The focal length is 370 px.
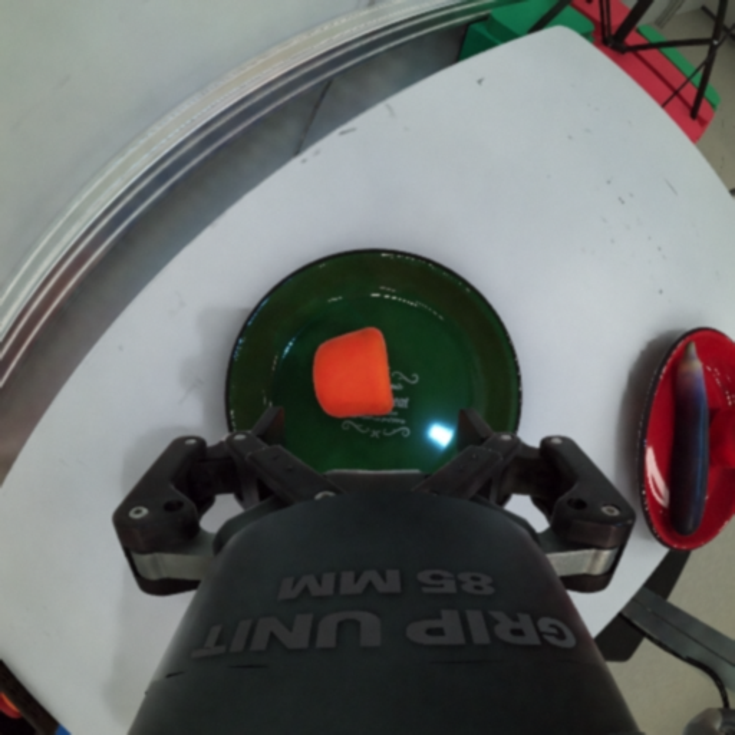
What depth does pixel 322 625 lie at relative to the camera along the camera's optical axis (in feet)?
0.10

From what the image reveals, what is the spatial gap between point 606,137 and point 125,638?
81.8 cm

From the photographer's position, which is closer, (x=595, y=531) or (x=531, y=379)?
(x=595, y=531)

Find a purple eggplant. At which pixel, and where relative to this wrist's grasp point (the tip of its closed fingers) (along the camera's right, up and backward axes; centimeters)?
(689, 431), offset (32.6, -3.8, -8.0)

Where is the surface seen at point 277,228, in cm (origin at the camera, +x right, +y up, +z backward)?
(-7.9, 12.2, -30.3)

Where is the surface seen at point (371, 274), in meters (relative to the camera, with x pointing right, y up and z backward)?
(0.003, 0.073, -0.284)

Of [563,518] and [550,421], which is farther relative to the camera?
[550,421]

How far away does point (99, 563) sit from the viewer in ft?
0.89

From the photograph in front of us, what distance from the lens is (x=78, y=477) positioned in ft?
0.91

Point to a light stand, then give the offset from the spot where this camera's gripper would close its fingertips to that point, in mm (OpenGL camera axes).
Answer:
(618, 42), offset (482, 657, -199)

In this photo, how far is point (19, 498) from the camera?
269 millimetres

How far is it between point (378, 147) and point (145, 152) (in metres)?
0.26

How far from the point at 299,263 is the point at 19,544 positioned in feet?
1.56

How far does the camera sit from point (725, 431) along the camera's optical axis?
0.27 m

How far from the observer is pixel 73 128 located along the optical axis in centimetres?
24.5

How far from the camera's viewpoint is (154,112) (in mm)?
316

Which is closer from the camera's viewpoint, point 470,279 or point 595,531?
point 595,531

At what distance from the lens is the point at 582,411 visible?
300 millimetres

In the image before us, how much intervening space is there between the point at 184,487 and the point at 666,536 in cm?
41.9
